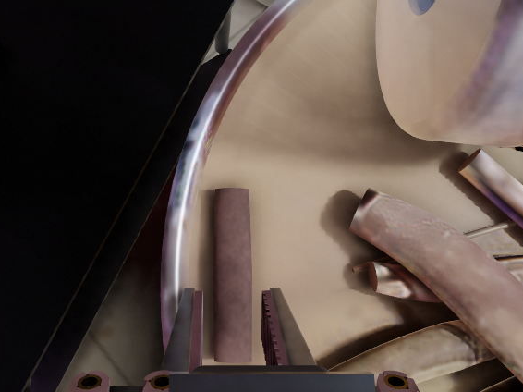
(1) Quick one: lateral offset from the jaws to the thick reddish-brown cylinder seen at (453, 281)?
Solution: 90mm to the right
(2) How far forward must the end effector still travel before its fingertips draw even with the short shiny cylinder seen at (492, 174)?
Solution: approximately 50mm
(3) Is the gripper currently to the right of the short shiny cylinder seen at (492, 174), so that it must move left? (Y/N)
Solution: N
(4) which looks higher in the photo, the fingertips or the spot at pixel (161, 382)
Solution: the fingertips
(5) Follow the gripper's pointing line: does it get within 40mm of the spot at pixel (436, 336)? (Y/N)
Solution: N
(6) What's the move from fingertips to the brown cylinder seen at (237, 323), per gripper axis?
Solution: 3mm to the right / 16mm down / 23mm forward
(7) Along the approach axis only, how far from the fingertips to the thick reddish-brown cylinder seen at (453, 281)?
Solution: approximately 15mm
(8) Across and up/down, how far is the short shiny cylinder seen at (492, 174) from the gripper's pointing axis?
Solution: 123mm to the right / 43mm up
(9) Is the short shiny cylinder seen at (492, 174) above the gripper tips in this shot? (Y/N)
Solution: Y
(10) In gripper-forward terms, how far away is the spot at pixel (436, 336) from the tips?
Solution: approximately 18mm
